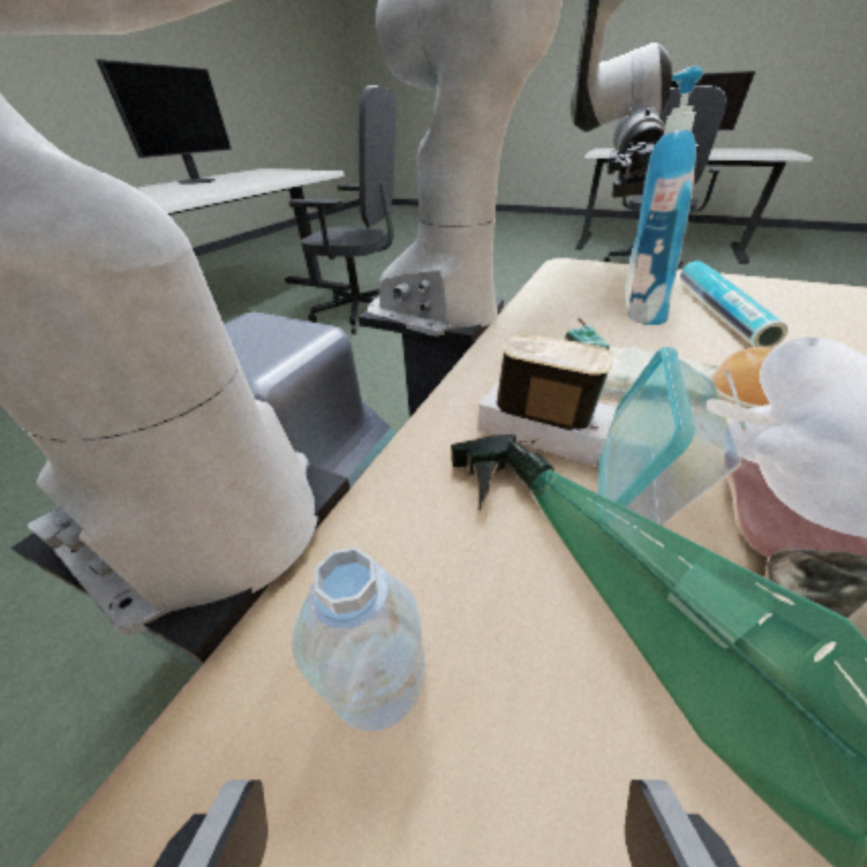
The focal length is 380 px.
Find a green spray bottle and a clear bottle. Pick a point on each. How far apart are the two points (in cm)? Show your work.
Green spray bottle: at (805, 754), depth ~ 15.6 cm
Clear bottle: at (356, 638), depth ~ 15.3 cm
Gap across the image ~ 19.0 cm
Depth gap = 15.6 - 15.3 = 0.3 cm
Total distance = sqrt(gap across the image**2 + depth gap**2) = sqrt(19.0**2 + 0.3**2) = 19.0 cm
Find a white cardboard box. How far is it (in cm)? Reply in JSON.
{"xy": [583, 441], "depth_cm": 36.8}
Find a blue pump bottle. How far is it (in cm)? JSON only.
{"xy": [660, 256], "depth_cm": 57.2}
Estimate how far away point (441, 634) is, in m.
0.26
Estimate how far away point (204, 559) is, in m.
0.25
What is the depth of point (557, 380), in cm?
34.5
